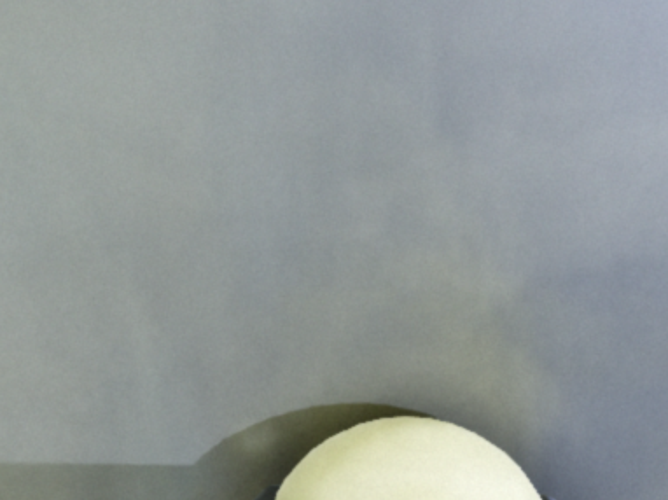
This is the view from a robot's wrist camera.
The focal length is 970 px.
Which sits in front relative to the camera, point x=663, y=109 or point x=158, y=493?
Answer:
Point x=663, y=109
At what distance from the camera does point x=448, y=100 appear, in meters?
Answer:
0.09 meters
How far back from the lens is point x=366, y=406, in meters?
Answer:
0.11 meters
